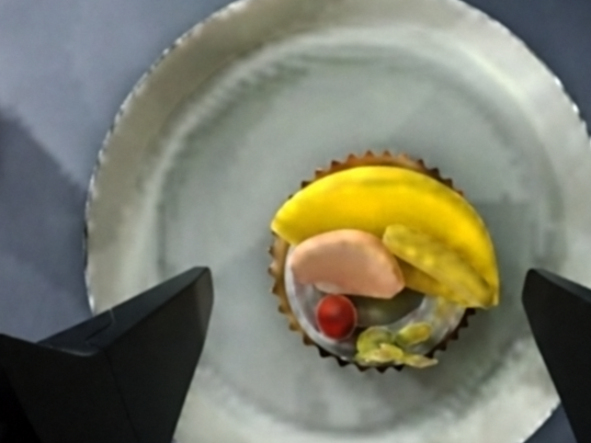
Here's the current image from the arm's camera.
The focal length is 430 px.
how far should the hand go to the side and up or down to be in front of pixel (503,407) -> Right 58 mm, down 63 mm
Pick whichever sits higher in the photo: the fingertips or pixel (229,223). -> Pixel (229,223)
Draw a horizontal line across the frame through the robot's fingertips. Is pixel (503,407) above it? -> No
